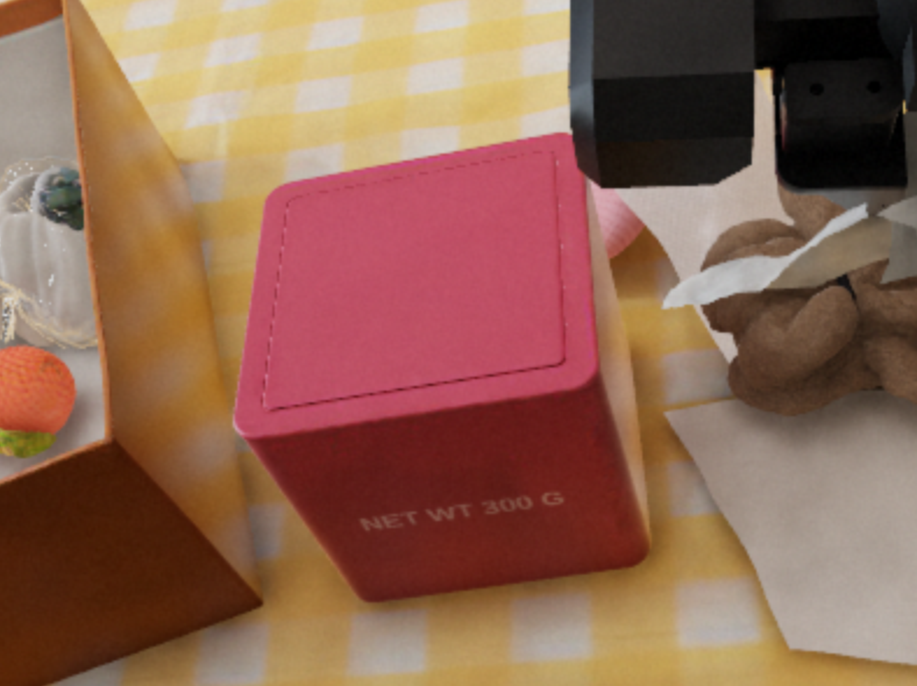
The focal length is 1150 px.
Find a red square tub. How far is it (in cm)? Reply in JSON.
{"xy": [392, 538], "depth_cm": 40.6}
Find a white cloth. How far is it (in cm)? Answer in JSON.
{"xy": [866, 531], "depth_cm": 41.5}
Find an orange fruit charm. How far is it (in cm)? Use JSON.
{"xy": [36, 389], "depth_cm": 49.3}
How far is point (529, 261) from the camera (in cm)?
37.1
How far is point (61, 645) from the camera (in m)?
0.434
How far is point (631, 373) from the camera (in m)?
0.479
